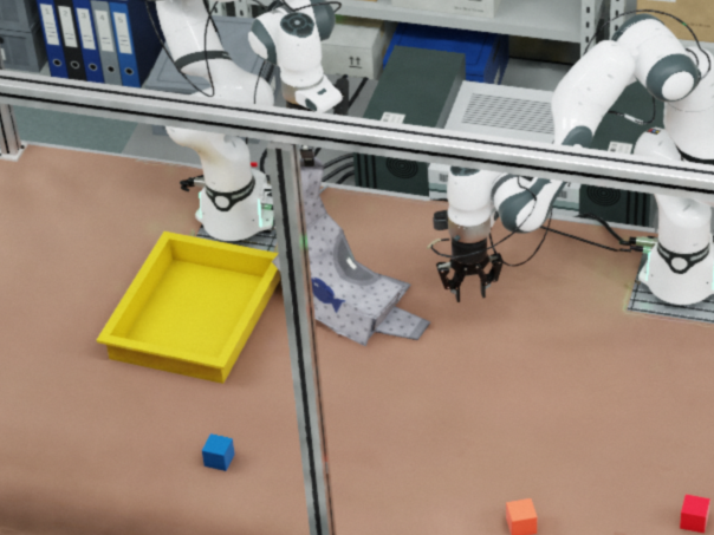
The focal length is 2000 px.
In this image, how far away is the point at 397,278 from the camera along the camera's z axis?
180.14 inches

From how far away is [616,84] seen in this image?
3960mm

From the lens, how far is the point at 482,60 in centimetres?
583.5

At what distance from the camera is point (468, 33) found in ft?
19.483

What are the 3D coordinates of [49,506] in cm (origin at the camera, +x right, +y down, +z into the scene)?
(-63.4, 49.2, 412.3)

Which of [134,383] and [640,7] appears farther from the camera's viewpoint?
[640,7]

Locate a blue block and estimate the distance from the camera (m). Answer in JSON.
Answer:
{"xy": [224, 449], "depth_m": 4.144}

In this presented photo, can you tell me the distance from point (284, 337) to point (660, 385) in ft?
2.732

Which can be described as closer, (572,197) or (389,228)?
(389,228)

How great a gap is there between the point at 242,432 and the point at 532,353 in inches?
25.89

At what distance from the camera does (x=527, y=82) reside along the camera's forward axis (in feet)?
20.046

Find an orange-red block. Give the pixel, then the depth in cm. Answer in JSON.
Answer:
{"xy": [520, 522], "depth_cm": 396.3}

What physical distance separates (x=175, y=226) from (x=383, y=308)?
63.6 cm

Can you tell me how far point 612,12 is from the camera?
5.487 metres

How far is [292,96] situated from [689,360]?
103.9 centimetres

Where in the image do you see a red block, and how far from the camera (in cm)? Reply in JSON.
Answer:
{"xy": [698, 517], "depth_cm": 394.6}

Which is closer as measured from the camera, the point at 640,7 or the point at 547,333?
the point at 547,333

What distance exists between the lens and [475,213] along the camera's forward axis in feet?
13.395

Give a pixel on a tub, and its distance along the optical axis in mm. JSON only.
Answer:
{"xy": [189, 282], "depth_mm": 4597}

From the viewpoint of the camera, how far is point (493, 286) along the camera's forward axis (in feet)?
14.874

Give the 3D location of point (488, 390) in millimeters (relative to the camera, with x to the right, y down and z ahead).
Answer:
(283, 264, 4297)
